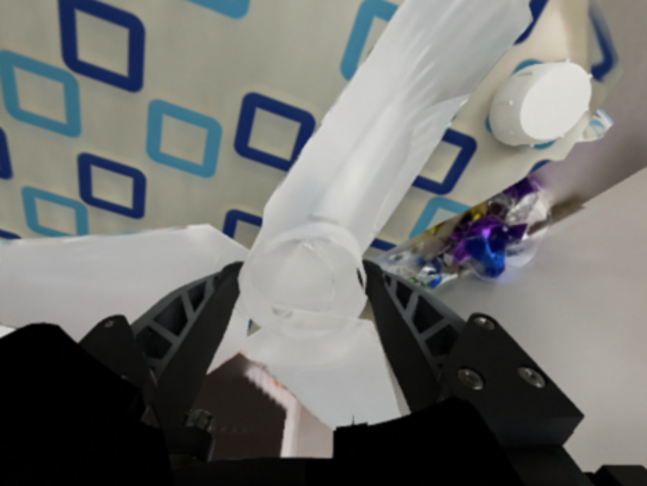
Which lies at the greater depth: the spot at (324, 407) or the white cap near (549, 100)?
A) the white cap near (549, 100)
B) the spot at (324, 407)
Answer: B)
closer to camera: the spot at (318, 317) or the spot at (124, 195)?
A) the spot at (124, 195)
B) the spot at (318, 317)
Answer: B)
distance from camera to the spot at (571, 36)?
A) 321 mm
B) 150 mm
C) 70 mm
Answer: B)
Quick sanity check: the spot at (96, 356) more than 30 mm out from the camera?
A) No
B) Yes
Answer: B)
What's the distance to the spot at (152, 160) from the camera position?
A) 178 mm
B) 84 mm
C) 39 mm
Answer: A)
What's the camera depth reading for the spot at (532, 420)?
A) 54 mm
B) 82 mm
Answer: A)
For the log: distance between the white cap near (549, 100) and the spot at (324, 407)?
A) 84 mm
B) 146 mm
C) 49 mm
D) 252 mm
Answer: D)
